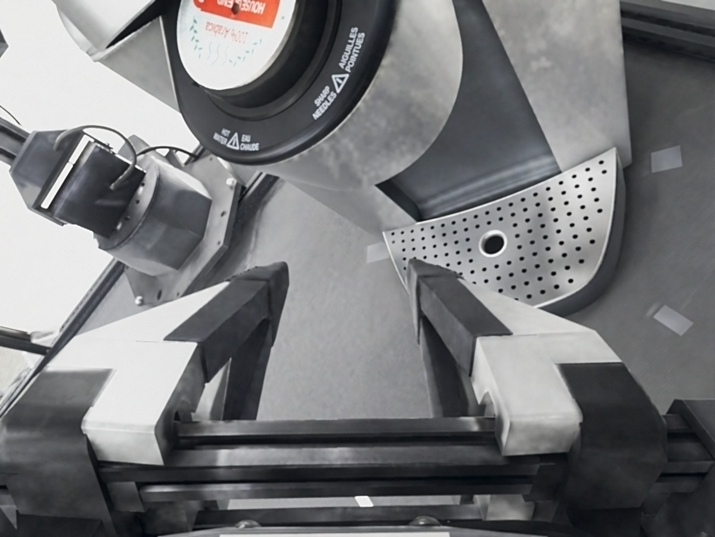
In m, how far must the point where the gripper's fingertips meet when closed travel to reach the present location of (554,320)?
0.081

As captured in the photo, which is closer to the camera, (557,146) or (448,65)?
(448,65)

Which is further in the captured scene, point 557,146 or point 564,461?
point 557,146

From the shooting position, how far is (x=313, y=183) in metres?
0.193

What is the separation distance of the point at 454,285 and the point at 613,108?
22.8 cm

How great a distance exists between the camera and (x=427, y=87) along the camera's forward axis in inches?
6.41

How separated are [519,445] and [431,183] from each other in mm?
311

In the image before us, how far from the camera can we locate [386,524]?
10.2 cm

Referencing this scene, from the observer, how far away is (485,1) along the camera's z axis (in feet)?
0.681

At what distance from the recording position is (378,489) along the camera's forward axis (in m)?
0.082

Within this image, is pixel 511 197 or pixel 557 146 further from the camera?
pixel 511 197

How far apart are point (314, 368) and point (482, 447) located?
0.372 meters

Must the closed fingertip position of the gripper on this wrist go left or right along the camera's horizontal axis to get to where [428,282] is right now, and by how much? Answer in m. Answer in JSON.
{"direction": "right", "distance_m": 0.024}

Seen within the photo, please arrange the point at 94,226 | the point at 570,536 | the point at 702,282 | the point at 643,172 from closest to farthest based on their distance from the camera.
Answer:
the point at 570,536 → the point at 702,282 → the point at 643,172 → the point at 94,226

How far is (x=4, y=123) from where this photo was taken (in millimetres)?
466

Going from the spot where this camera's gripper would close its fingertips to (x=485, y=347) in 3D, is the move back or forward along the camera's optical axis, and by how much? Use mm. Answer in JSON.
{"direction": "back", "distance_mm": 76}

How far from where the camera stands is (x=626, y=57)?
37.1 cm

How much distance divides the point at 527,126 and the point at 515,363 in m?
0.272

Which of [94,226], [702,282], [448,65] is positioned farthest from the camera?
[94,226]

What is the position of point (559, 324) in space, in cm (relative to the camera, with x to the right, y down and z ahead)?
(4.2, 1.2, 9.6)

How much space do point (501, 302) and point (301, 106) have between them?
0.086 meters

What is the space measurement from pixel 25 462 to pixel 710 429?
116mm

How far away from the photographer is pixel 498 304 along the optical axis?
4.35 inches

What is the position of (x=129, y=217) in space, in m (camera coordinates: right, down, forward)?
(-0.255, -0.057, 0.518)

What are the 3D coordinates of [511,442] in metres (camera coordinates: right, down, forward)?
(0.026, 0.029, 0.077)

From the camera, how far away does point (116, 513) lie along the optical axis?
8.4 cm

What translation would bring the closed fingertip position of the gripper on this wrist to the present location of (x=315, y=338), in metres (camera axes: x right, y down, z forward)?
(-0.037, 0.069, 0.290)
